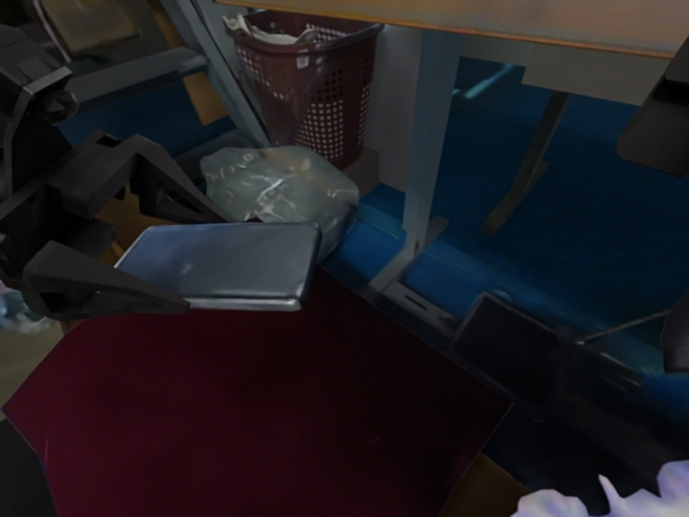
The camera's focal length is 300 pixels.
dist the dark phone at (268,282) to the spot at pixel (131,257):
125 mm
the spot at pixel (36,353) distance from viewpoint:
844 mm
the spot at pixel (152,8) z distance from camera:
1308 mm
